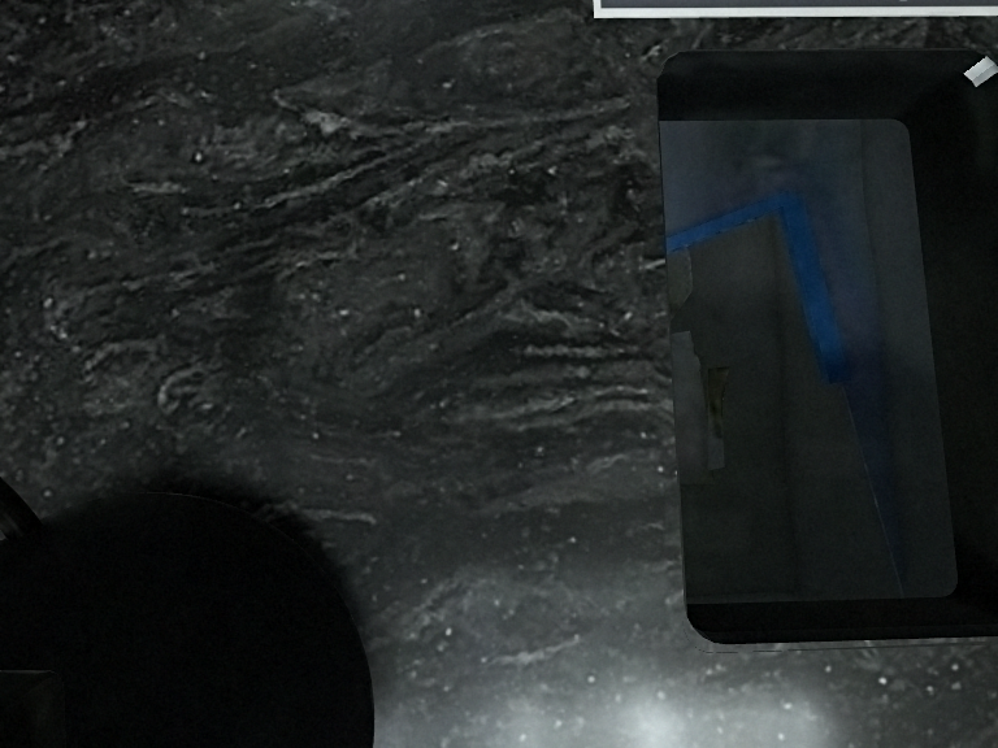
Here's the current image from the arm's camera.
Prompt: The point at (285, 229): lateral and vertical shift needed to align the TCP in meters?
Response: Left 0.086 m, then up 0.088 m

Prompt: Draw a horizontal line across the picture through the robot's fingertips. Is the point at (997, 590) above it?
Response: Yes

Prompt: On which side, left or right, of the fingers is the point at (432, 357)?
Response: Left

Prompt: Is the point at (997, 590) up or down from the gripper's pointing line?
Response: Down

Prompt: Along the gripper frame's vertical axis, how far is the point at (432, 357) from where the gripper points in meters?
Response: Up 0.038 m

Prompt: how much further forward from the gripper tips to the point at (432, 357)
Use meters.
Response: 0.147 m

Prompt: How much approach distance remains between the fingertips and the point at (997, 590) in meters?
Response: 0.168 m

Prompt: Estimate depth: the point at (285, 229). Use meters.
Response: 0.213 m

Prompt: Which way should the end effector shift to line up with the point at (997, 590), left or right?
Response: Right

